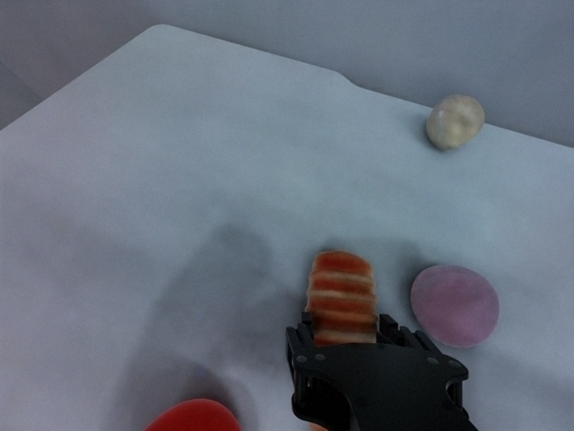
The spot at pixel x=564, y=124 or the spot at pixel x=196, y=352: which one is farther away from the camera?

the spot at pixel x=564, y=124

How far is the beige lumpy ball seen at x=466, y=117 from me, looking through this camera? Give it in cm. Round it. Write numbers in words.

twenty-six centimetres

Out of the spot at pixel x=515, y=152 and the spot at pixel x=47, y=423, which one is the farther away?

the spot at pixel x=515, y=152

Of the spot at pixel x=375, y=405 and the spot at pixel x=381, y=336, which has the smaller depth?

the spot at pixel x=375, y=405

